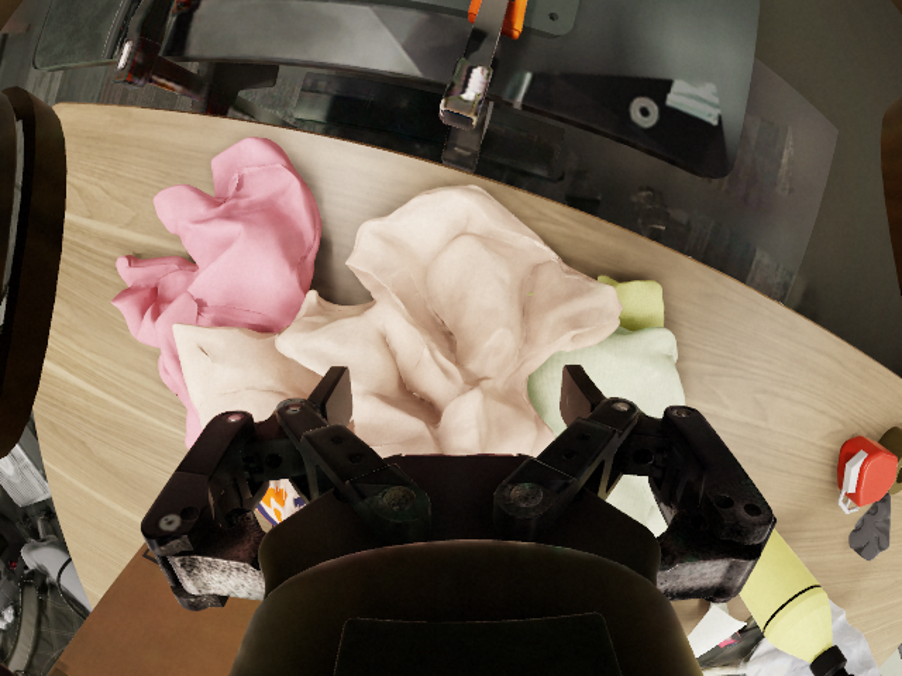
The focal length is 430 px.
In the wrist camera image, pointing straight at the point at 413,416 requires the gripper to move down.
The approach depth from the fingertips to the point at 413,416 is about 26 millimetres.
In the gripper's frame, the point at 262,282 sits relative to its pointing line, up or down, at 28 millimetres up.
